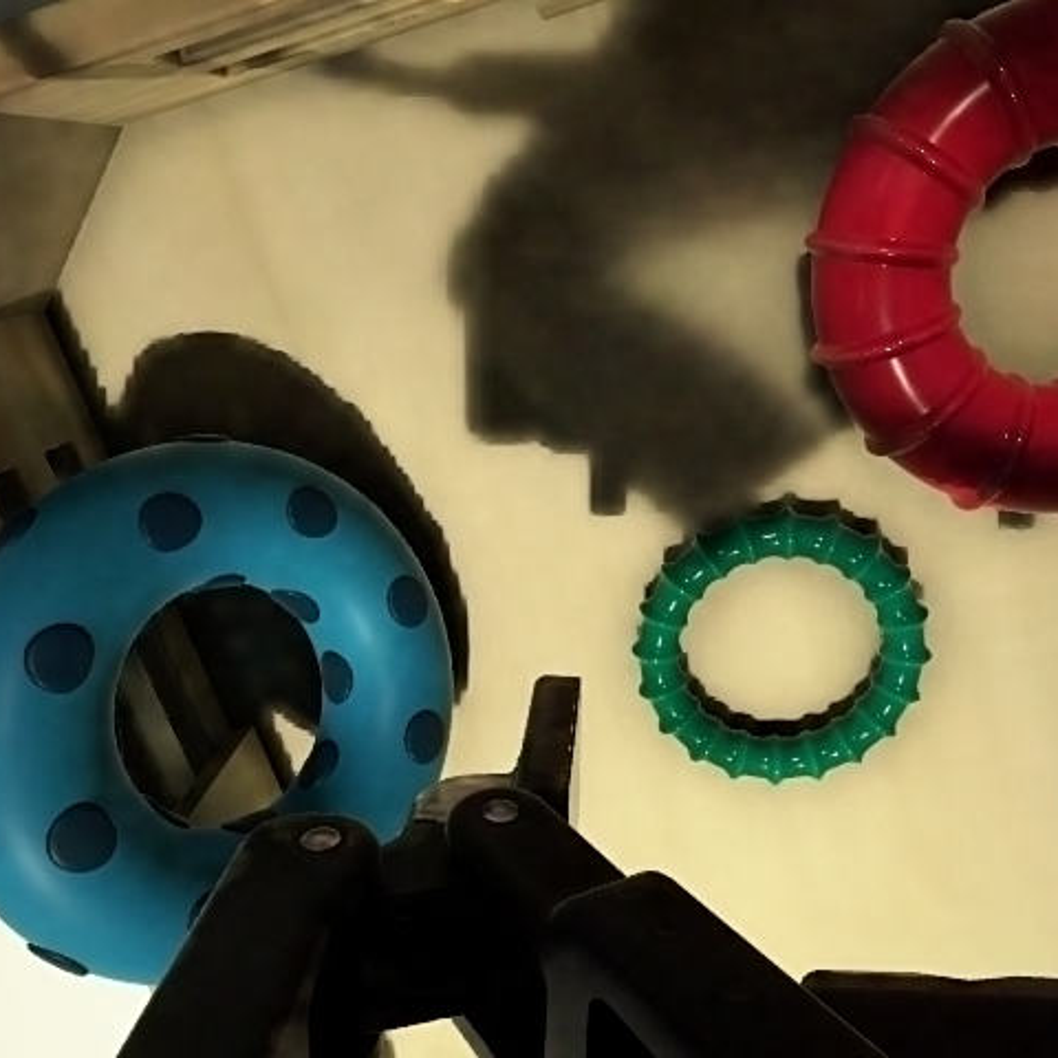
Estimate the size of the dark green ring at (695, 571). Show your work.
Physical size ≈ 5.9 cm
Edge pixels: (652, 703), (911, 588)
Size in the image = sqrt((911 - 652)^2 + (703 - 588)^2) = 283 px
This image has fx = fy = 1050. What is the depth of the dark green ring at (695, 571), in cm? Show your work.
Distance = focal length * physical size / size in the image = 1050 * 5.9 / 283 = 21.9 cm
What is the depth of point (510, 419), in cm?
21.9
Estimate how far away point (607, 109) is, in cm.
20.0
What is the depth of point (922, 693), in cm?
23.6
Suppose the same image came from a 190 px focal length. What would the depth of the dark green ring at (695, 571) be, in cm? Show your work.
Distance = focal length * physical size / size in the image = 190 * 5.9 / 283 = 4.0 cm
